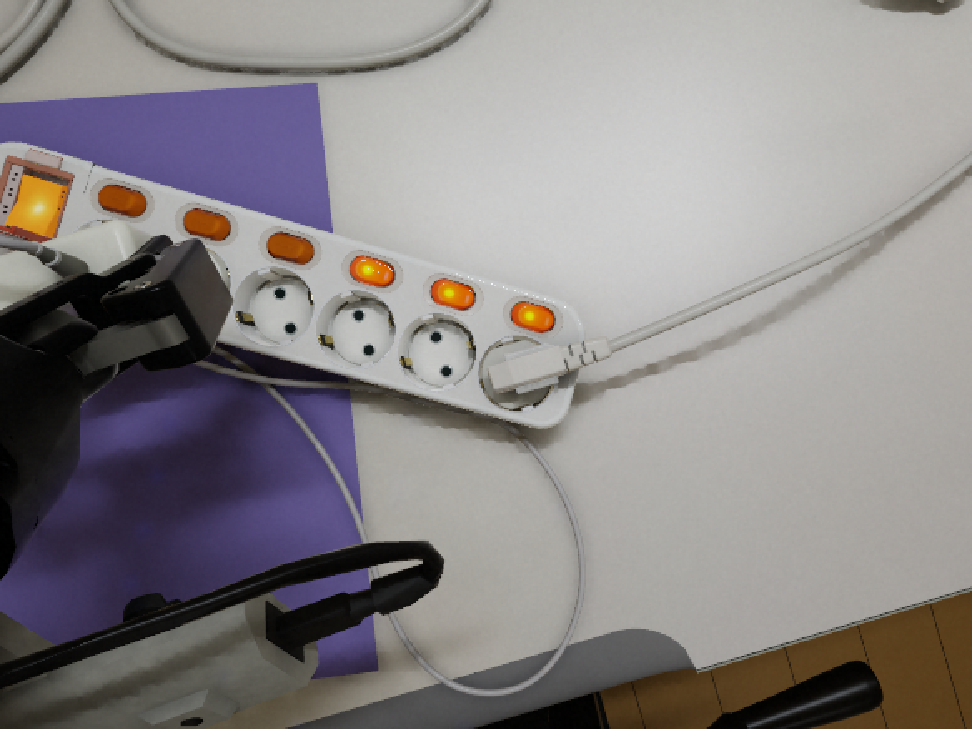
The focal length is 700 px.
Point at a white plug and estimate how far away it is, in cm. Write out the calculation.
Pixel: (503, 366)
Edge pixels: (484, 384), (610, 346)
Span in pixels = sqrt((610 - 484)^2 + (384 - 346)^2) = 132 px
True span ≈ 6.9 cm
Distance = focal length * true span / span in pixels = 700 * 6.9 / 132 = 36.6 cm
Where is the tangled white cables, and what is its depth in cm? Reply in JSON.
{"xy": [177, 50], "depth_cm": 38.1}
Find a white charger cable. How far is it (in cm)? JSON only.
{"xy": [568, 636], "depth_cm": 39.6}
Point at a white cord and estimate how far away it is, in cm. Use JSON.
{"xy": [778, 277], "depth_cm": 33.7}
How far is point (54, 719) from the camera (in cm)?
18.8
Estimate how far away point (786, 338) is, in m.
0.41
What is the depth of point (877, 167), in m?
0.41
